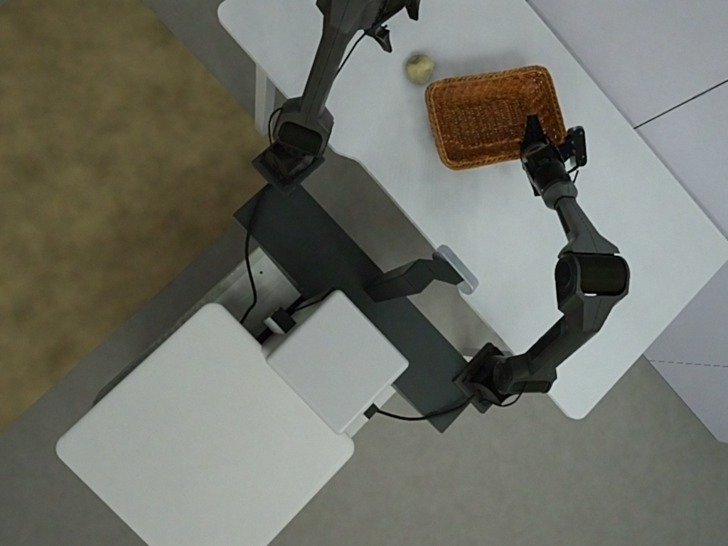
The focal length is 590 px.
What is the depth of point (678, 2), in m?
1.112
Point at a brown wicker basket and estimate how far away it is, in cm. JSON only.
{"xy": [475, 90], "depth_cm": 128.0}
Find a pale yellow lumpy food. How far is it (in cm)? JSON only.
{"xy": [421, 64], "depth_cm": 127.1}
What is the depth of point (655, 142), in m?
1.402
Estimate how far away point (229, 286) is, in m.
1.373
